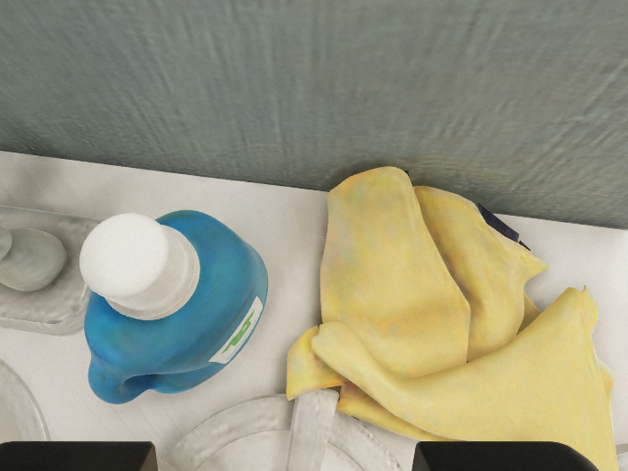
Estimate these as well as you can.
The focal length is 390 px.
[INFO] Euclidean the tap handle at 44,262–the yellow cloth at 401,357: 166 millimetres
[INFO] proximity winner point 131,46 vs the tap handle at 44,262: point 131,46
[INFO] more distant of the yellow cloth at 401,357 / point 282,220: point 282,220
